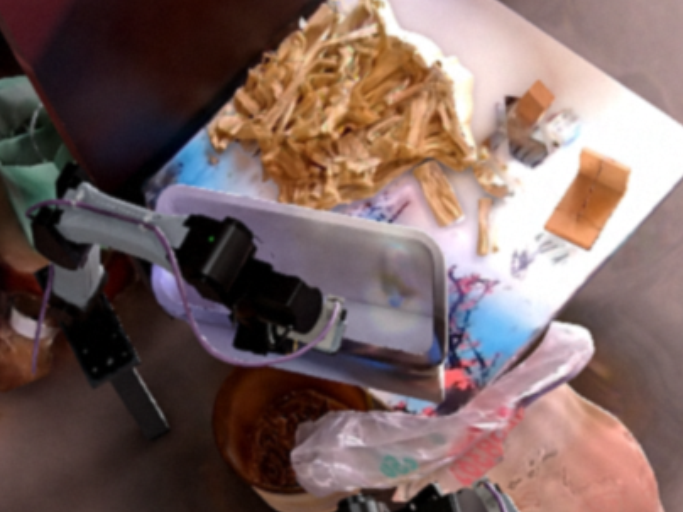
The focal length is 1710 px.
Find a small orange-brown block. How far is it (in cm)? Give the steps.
Position in the image: (536, 102)
Endpoints: (528, 89), (534, 165)
Apparent size = sqrt((534 - 528)**2 + (165 - 89)**2) = 76 px
Real size ~ 10.8 cm
Distance from the camera = focal length * real size / apparent size = 1710 * 10.8 / 76 = 243.0 cm
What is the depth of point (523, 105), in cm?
245.1
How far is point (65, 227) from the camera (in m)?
2.038
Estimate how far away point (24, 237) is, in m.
2.975
